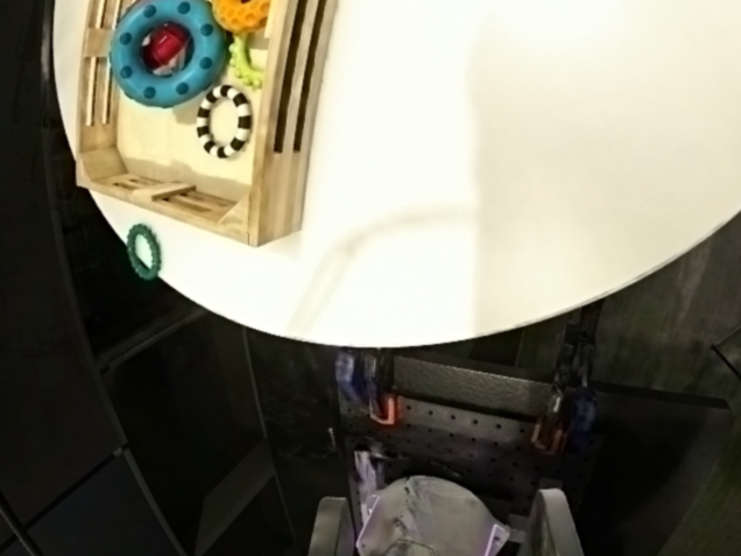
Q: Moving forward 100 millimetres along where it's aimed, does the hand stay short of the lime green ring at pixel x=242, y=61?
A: yes
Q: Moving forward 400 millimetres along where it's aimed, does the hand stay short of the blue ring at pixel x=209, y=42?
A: no
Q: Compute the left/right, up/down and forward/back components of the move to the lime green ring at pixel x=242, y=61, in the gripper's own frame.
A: left 142 millimetres, up 155 millimetres, forward 239 millimetres
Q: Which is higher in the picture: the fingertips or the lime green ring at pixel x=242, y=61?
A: the lime green ring at pixel x=242, y=61
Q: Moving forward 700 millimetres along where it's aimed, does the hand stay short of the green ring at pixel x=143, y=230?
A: no
